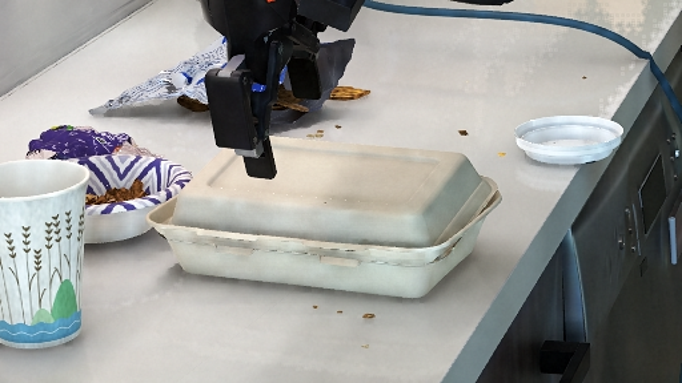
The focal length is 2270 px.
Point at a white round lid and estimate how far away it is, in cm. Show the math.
Position in the image: (557, 138)
Edge pixels: (516, 140), (620, 140)
Apparent span = 620 - 516 = 104 px
True span: about 8.7 cm
Distance from the camera = focal length * true span / apparent span = 2270 * 8.7 / 104 = 189.9 cm
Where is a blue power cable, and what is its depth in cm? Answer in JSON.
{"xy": [661, 81], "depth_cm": 223.9}
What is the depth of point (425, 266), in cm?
160.1
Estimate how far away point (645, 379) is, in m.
2.292
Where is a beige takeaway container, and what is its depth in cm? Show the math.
Position in the image: (378, 206)
Edge pixels: (166, 201), (480, 229)
Apparent span = sqrt((480 - 166)^2 + (229 - 201)^2) = 315 px
True span: about 23.5 cm
Distance from the camera = focal length * true span / apparent span = 2270 * 23.5 / 315 = 169.3 cm
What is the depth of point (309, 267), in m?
1.638
